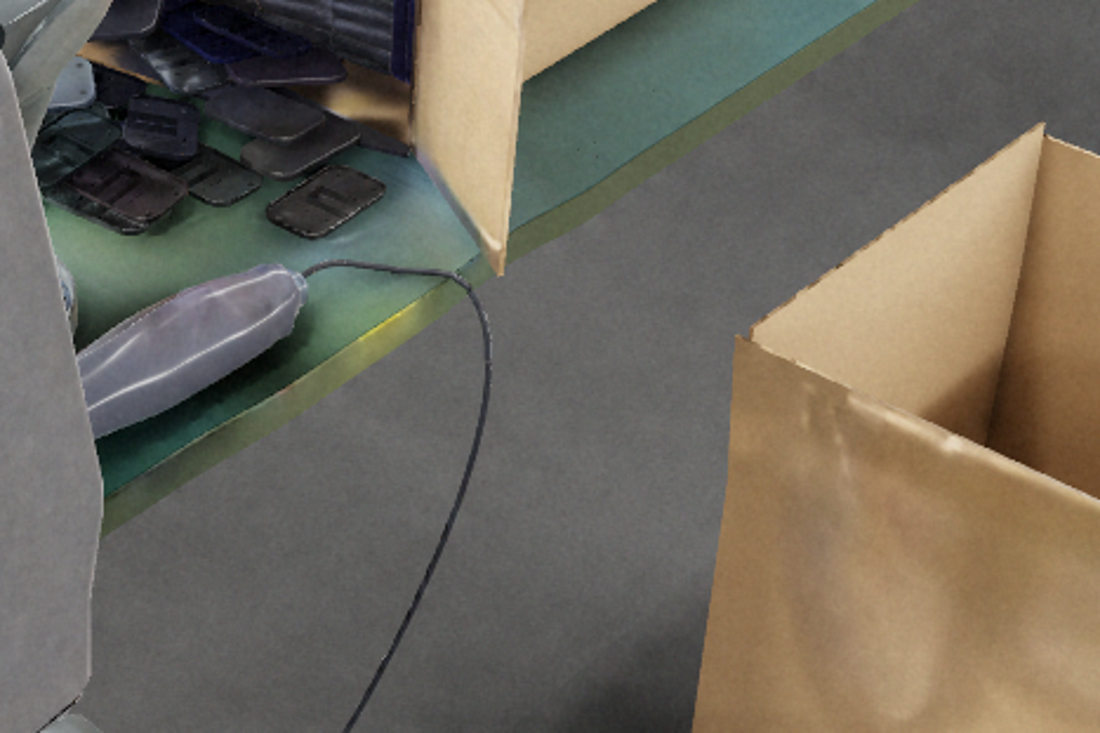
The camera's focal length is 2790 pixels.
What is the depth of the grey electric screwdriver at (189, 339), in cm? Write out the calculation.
Real span ≈ 4.7 cm
Opposite edges: (168, 297), (211, 383)
Span in pixels = √((211 - 168)² + (383 - 297)²) = 96 px
Distance = focal length × real span / span in pixels = 2790 × 4.7 / 96 = 136.6 cm
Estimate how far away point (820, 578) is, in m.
1.763
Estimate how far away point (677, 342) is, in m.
2.707
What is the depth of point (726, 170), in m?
2.979
